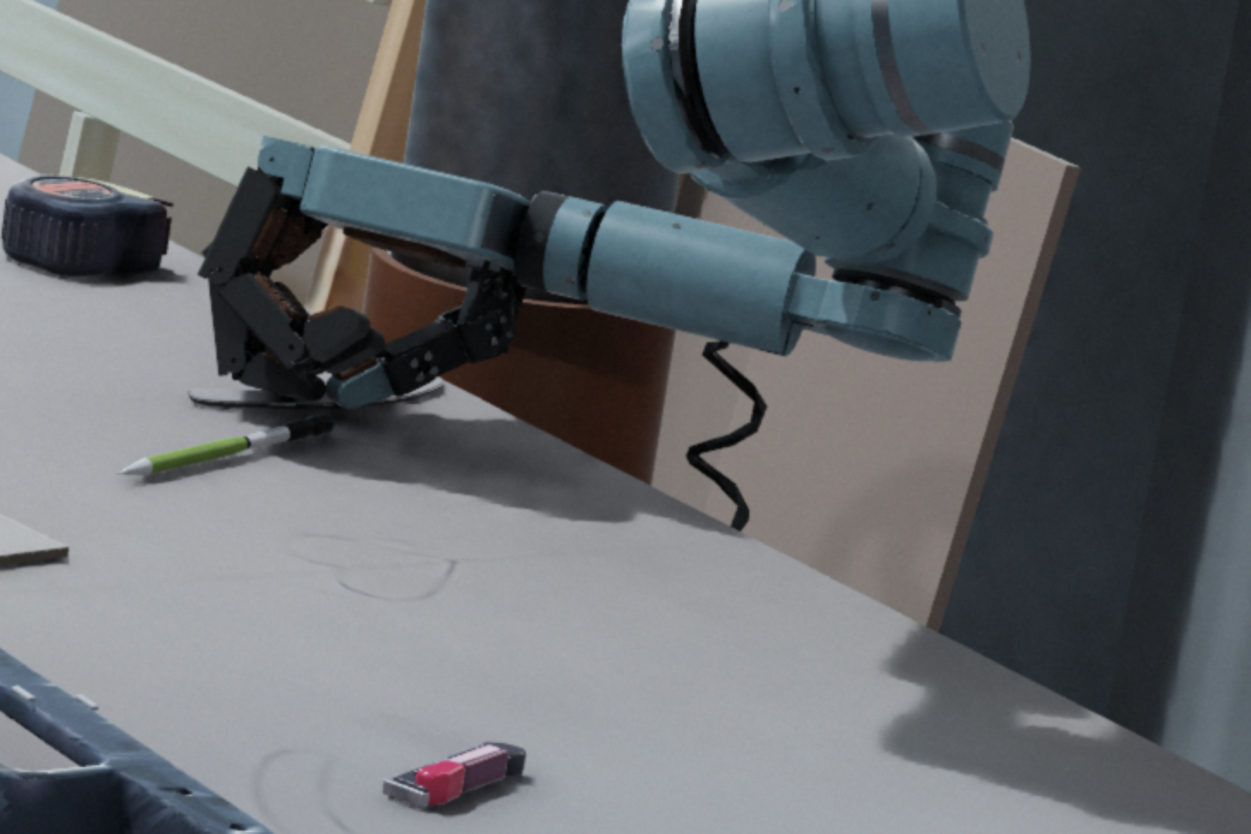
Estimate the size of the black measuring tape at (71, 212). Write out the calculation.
Actual size ~ 8.1 cm
Opposite edges: (3, 217), (168, 239)
Apparent size = sqrt((168 - 3)**2 + (239 - 217)**2) = 166 px
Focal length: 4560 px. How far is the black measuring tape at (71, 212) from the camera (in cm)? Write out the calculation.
Depth = focal length * actual size / apparent size = 4560 * 8.1 / 166 = 222.5 cm
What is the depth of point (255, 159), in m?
3.71
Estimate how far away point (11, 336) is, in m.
2.08
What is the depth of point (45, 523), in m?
1.81
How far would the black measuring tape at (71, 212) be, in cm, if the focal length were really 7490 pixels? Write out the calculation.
Depth = focal length * actual size / apparent size = 7490 * 8.1 / 166 = 365.5 cm
